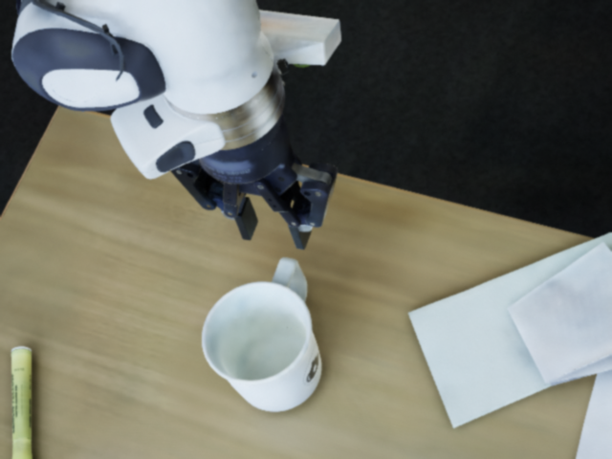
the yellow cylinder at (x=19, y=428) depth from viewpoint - 1.56m
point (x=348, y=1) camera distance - 2.65m
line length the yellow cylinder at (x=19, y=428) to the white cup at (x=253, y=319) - 0.23m
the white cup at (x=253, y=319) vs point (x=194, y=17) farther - the white cup at (x=253, y=319)
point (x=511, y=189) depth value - 2.43m
